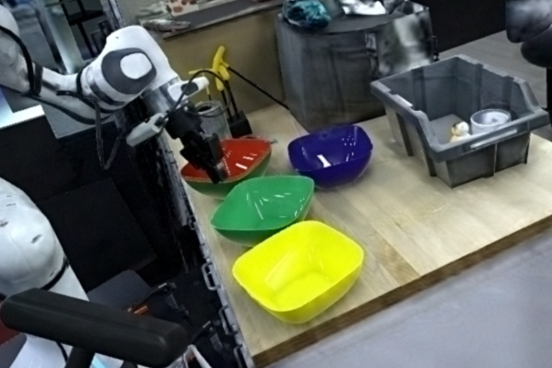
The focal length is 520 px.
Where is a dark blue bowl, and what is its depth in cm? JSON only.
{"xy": [347, 153], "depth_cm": 133.9}
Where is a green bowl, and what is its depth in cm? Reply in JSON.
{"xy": [265, 199], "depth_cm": 118.7}
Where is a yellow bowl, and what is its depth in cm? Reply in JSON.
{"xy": [298, 256], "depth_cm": 99.0}
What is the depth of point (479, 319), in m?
1.074
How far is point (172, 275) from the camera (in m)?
2.554
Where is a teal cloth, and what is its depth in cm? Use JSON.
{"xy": [305, 11], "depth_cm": 148.1}
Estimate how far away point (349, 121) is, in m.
1.524
